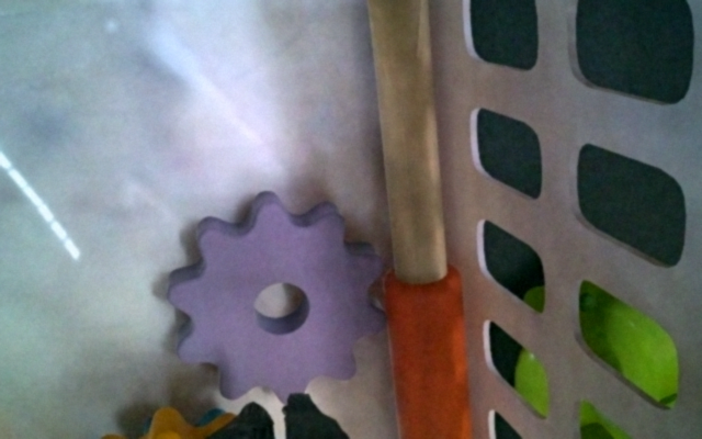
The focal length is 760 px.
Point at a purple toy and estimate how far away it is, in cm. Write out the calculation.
Pixel: (327, 262)
Edge pixels: (269, 191), (282, 403)
Span in the image = sqrt((282 - 269)^2 + (403 - 191)^2) = 212 px
True span ≈ 5.3 cm
Depth = focal length * true span / span in the image = 760 * 5.3 / 212 = 19.0 cm
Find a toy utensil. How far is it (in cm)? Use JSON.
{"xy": [436, 342], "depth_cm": 17.9}
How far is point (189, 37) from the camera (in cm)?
16.5
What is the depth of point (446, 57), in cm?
16.9
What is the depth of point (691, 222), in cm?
10.6
